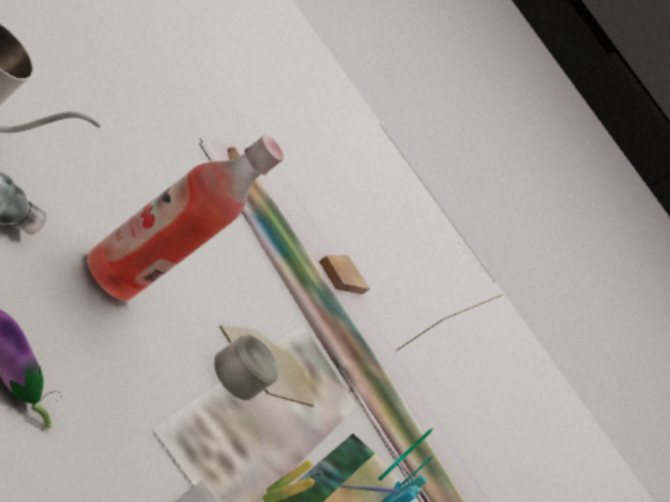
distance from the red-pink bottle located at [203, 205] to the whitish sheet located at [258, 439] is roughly twenty-seven centimetres
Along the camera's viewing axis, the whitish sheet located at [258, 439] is one hundred thirty-eight centimetres out.
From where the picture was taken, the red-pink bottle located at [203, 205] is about one hundred twenty-six centimetres away.
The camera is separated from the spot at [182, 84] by one hundred seventy-six centimetres.
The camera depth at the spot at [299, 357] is one hundred fifty-six centimetres.
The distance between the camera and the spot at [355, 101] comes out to two hundred twenty-nine centimetres.
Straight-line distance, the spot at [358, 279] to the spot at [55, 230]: fifty-seven centimetres.
